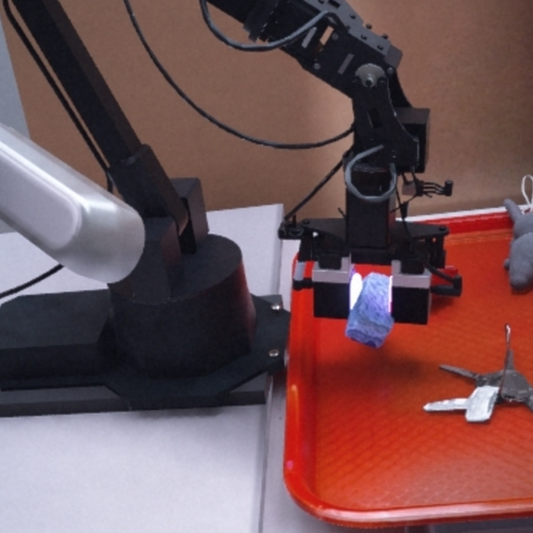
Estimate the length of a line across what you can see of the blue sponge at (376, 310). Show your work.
Real size ≈ 2.7 cm
Endpoints: (355, 302), (391, 316)
Size in pixels = √((391 − 355)² + (316 − 302)²) = 39 px
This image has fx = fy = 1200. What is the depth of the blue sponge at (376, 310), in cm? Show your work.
Depth = focal length × real size / size in pixels = 1200 × 2.7 / 39 = 83.1 cm
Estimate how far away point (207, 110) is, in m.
1.094
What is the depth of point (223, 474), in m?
0.795
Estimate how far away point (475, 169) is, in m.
1.101
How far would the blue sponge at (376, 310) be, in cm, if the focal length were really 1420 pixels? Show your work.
Depth = focal length × real size / size in pixels = 1420 × 2.7 / 39 = 98.3 cm
